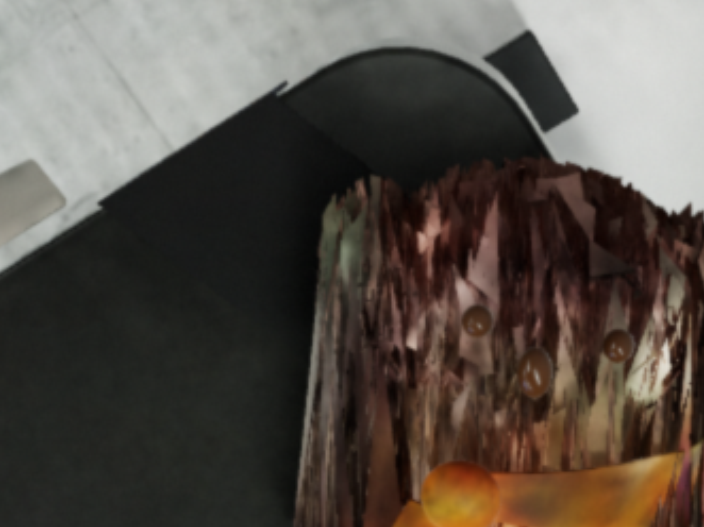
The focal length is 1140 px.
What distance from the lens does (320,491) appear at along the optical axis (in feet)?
0.431

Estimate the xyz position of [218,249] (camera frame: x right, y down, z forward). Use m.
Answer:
(-0.016, -0.002, 0.141)

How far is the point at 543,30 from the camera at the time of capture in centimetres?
87.3

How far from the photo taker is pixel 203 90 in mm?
914

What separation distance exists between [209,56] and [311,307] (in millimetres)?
790

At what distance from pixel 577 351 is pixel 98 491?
7.1 cm

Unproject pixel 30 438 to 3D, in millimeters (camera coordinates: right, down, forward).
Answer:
(-40, 22, 151)

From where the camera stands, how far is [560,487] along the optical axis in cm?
11.7

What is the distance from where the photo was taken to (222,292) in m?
0.143

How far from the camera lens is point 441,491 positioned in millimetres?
115

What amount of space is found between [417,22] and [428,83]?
768 millimetres

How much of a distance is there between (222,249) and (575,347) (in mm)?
49

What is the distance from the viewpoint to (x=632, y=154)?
891 mm

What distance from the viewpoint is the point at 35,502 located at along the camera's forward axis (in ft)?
0.505

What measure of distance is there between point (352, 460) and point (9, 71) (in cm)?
85.7

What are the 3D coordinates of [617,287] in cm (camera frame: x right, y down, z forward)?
(2.7, 0.3, 11.3)

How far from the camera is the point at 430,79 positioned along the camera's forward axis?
13.3cm
